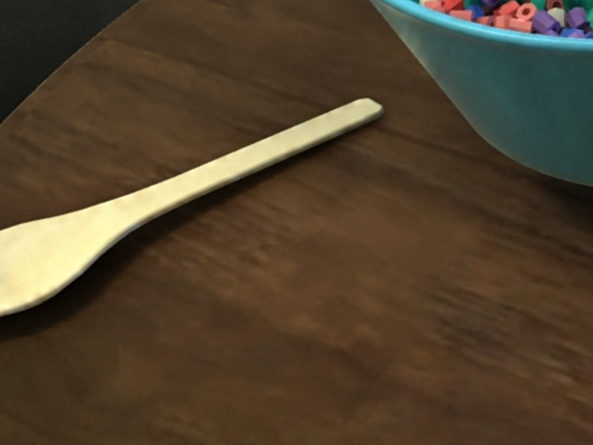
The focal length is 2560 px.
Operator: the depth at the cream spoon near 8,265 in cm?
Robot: Relative to the camera, the cream spoon near 8,265 sits at a depth of 69.6 cm.
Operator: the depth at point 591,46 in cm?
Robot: Relative to the camera, point 591,46 sits at a depth of 58.1 cm.
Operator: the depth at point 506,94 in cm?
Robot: Relative to the camera, point 506,94 sits at a depth of 61.8 cm.
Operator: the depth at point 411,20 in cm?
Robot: Relative to the camera, point 411,20 sits at a depth of 61.3 cm.
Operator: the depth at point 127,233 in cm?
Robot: Relative to the camera, point 127,233 sits at a depth of 69.4 cm.
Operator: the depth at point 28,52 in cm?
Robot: Relative to the camera, point 28,52 sits at a depth of 167.9 cm.
